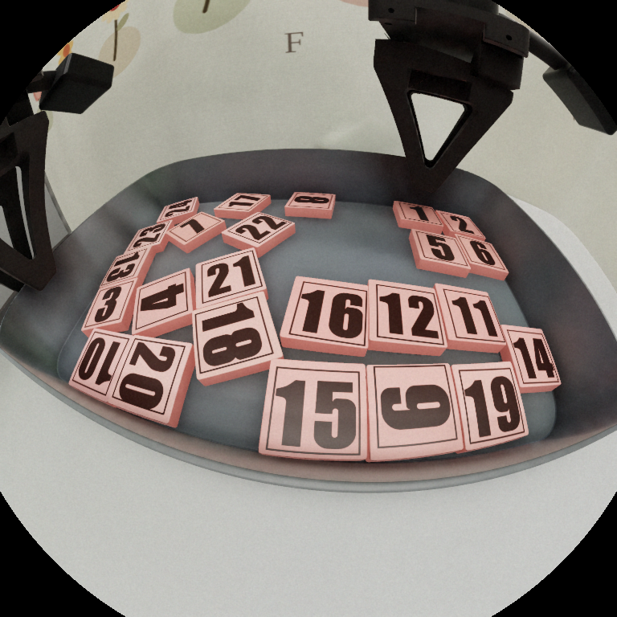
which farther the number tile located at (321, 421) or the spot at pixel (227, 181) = the spot at pixel (227, 181)
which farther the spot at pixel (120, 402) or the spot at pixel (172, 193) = the spot at pixel (172, 193)
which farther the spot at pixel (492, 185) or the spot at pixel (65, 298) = the spot at pixel (492, 185)
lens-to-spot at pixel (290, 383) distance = 7.1cm
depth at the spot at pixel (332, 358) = 8.4cm
